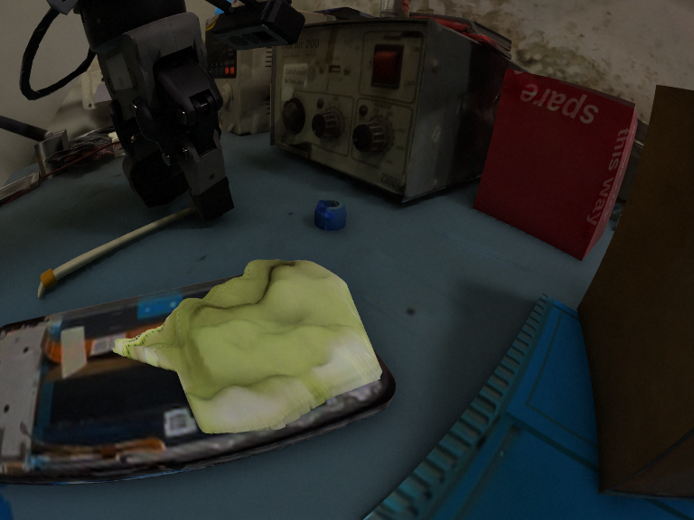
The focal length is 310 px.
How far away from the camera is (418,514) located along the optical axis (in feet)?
0.215

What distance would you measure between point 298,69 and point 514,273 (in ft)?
0.825

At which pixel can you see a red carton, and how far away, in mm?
[567,126], 167 mm

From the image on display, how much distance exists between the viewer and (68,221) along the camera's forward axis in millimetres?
182

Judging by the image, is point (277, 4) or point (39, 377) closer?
point (39, 377)

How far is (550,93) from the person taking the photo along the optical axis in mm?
165

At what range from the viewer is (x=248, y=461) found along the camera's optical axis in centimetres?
7.8

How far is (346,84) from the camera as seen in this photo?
8.70 inches

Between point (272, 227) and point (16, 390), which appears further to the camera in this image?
point (272, 227)

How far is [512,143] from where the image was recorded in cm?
20.1

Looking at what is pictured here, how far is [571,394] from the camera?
0.098 meters

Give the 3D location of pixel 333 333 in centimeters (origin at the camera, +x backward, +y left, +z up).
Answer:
(-9.8, 0.4, -2.3)

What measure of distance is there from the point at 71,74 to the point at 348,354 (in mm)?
235

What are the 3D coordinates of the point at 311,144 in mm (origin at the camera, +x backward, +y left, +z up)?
(-279, 33, 108)

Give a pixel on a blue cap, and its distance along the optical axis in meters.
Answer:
(325, 210), 0.188 meters

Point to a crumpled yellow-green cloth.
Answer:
(311, 340)

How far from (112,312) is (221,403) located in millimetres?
71

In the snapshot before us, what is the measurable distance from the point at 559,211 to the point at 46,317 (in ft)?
1.038

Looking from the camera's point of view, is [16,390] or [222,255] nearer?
[16,390]

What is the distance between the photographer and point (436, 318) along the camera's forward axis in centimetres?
13.8
